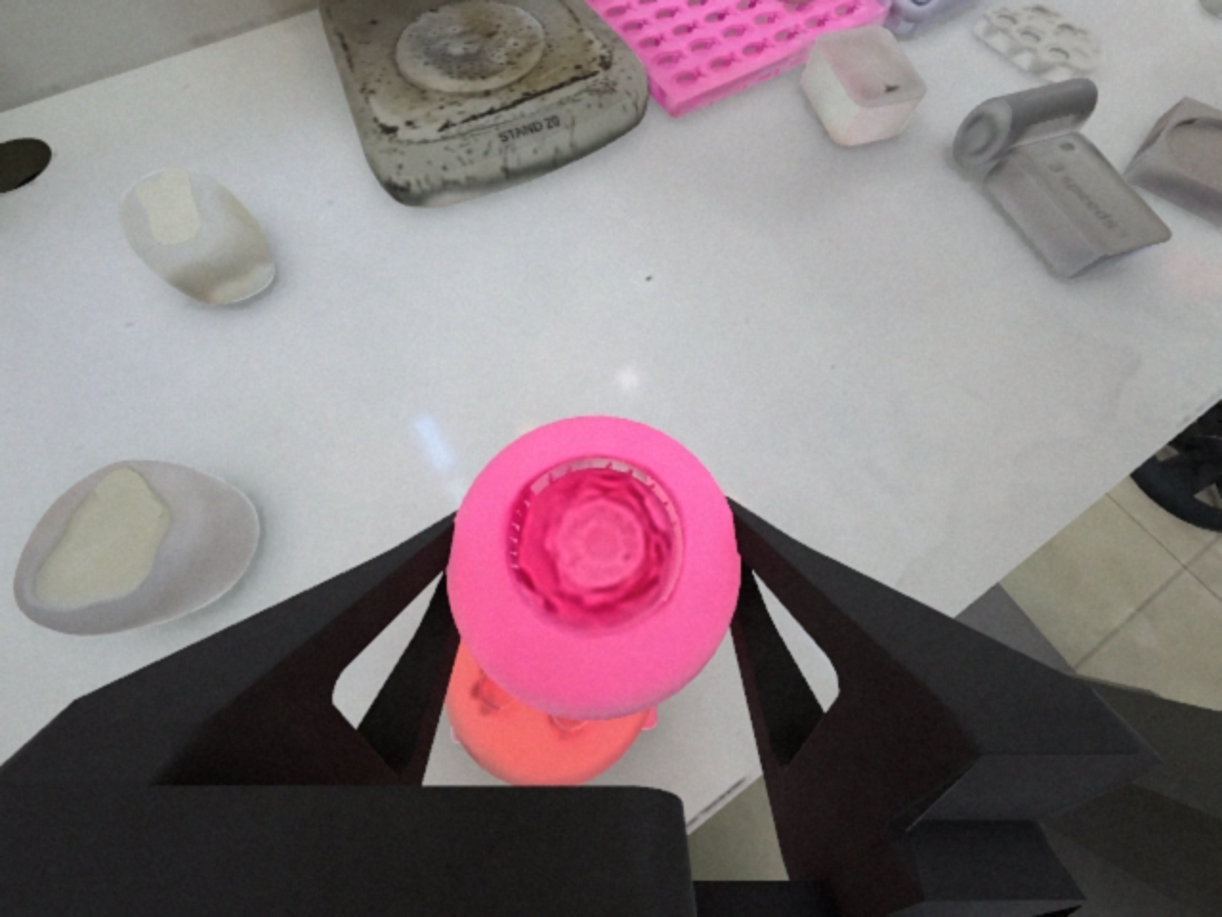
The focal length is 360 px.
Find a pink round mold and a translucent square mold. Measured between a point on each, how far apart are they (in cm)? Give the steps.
Pink round mold: at (564, 512), depth ≈ 10.6 cm
Translucent square mold: at (842, 67), depth ≈ 24.2 cm
Difference across the image ≈ 32.2 cm
Depth difference = 24.2 − 10.6 = 13.6 cm
Distance = √(difference across the image² + depth difference²) = √(32.2² + 13.6²) = 35.0 cm
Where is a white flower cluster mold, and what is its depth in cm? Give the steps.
Position in the image: (1053, 60)
Opposite edges: (992, 7), (1094, 74)
Size in pixels = √((1094 − 992)² + (74 − 7)²) = 122 px
Actual size ≈ 9.3 cm
Distance = focal length × actual size ÷ size in pixels = 360 × 9.3 ÷ 122 = 27.4 cm
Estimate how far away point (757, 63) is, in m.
0.262
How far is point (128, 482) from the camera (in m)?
0.148
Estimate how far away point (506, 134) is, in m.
0.227
